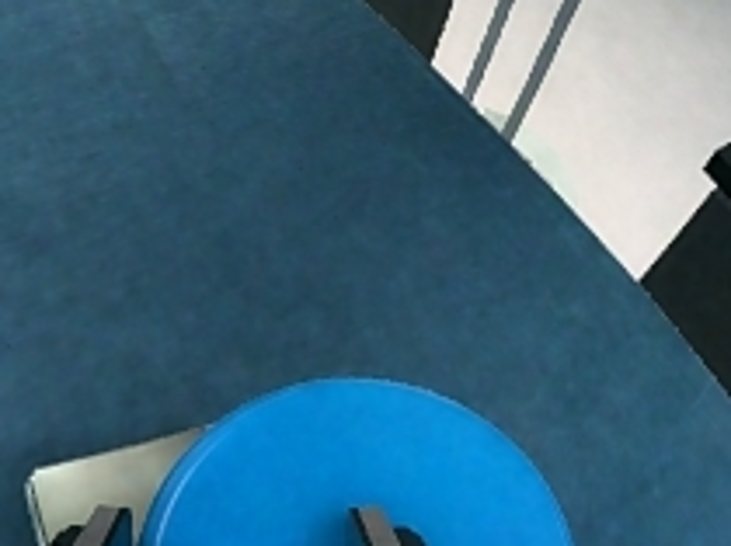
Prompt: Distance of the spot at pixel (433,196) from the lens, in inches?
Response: 12.9 inches

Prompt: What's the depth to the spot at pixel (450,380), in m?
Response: 0.272 metres

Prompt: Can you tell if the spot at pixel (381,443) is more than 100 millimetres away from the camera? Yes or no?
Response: yes

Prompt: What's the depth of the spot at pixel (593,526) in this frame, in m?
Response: 0.249 metres

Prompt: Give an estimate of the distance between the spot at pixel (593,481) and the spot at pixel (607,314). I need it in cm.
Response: 8.4 centimetres

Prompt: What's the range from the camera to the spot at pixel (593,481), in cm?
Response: 26.0 centimetres

